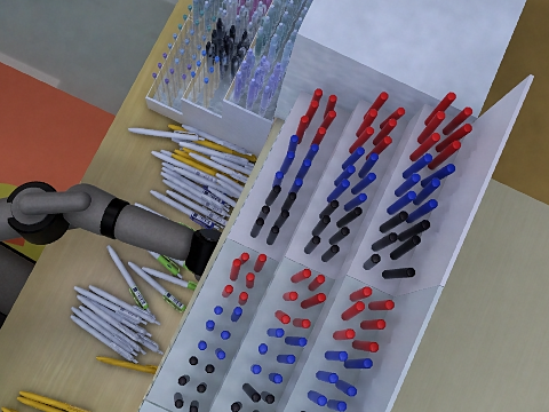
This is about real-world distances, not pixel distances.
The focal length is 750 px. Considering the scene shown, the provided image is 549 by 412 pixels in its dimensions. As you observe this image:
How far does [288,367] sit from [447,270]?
0.271 meters

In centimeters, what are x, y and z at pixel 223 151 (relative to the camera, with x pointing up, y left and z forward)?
(10.2, 9.6, 141.1)

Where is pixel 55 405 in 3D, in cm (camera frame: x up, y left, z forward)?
(-34.7, 38.0, 130.7)

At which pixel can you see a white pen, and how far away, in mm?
(118, 350), 1332 mm

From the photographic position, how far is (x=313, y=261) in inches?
34.11

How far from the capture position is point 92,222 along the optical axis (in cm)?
117.2

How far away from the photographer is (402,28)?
831 millimetres

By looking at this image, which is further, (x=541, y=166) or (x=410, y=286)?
(x=541, y=166)

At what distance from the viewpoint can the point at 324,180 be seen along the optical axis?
0.885 meters

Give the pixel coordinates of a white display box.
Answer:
(388, 188)

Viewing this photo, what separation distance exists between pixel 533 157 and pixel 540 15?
0.234m

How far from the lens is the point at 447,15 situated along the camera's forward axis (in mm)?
839

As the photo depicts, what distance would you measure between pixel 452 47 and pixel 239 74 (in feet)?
1.194

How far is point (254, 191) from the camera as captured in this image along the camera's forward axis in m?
0.936

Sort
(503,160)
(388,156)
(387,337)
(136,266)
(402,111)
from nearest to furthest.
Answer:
(387,337) → (402,111) → (388,156) → (503,160) → (136,266)

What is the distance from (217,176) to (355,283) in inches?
25.00

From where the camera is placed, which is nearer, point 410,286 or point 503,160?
point 410,286

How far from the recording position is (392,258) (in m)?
0.796

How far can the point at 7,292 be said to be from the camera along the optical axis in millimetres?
1864
